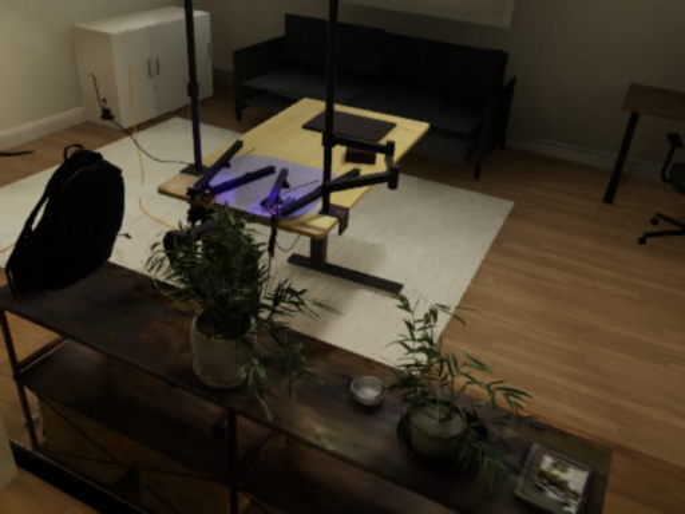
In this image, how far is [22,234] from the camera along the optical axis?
1889 millimetres

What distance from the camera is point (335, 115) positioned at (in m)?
3.019

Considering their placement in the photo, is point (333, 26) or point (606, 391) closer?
point (333, 26)

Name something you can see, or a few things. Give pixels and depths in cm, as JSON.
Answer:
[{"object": "black bag", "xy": [47, 259], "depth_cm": 190.1}, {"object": "small potted plant", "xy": [427, 419], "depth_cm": 147.0}, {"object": "green plant", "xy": [224, 355], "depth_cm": 156.6}, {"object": "small white bowl", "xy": [371, 395], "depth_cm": 165.0}]

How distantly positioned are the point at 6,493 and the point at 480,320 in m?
2.237

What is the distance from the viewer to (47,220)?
185.6 centimetres

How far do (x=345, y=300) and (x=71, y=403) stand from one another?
1.619m

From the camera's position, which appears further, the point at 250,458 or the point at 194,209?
the point at 194,209

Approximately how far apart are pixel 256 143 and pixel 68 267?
1.045 meters

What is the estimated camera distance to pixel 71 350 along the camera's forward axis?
2.217m

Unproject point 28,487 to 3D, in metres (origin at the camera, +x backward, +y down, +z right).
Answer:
(-2.244, 0.821, -1.116)

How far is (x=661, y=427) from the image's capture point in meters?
2.700

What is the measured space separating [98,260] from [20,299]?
25.9 cm

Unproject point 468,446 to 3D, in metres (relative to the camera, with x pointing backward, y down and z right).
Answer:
(-1.416, 0.425, 0.284)

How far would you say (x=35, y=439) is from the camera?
2.244 metres

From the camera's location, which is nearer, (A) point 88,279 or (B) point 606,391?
(A) point 88,279

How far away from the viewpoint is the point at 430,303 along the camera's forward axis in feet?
11.041

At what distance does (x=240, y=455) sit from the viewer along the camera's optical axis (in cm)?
185.6
